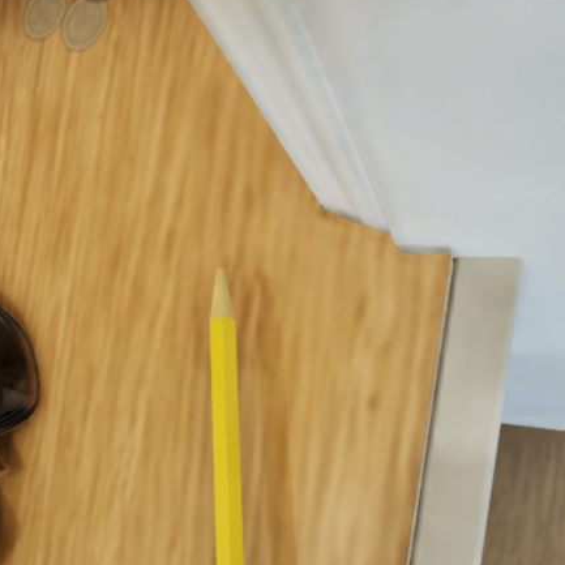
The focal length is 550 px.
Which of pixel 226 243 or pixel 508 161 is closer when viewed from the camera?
pixel 508 161

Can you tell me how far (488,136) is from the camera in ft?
0.350

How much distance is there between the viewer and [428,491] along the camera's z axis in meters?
0.146

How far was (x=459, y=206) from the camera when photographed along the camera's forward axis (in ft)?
0.440

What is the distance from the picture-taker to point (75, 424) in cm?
17.9

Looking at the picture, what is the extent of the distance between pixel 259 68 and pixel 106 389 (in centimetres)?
11.5

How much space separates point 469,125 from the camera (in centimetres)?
10.4

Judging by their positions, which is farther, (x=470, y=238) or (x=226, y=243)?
(x=226, y=243)

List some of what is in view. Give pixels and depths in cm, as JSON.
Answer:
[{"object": "pencil", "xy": [219, 352], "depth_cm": 13.9}]

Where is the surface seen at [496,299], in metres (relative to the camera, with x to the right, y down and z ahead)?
(0.056, 0.008, 0.157)

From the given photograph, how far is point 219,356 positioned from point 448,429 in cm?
6.6

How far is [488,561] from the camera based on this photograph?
0.751m

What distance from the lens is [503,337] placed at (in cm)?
15.4

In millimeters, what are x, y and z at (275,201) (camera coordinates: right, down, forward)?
(-4, -21, 178)

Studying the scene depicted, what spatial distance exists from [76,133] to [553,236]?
0.532ft

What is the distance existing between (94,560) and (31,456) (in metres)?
0.046

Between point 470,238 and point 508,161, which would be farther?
point 470,238

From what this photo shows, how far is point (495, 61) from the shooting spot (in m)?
0.089
